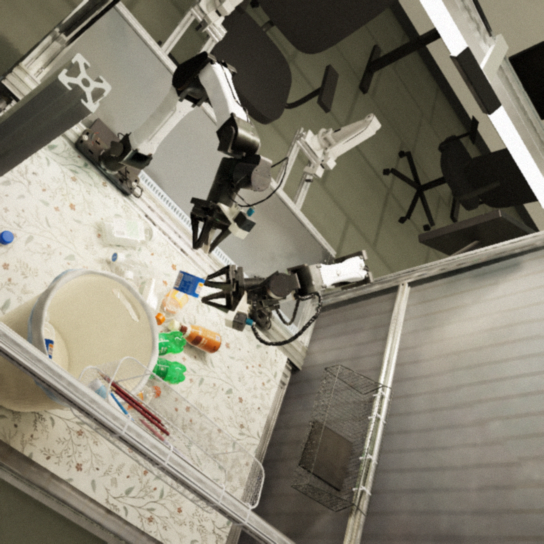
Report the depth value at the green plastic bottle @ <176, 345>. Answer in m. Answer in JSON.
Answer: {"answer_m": 1.69}
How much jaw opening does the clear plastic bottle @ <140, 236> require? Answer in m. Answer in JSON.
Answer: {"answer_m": 0.08}
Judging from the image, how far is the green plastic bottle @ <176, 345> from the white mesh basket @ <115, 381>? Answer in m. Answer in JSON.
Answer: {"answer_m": 0.52}
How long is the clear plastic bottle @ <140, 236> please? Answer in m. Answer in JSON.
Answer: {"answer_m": 0.14}
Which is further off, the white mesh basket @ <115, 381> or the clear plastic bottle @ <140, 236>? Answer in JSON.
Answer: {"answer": "clear plastic bottle"}
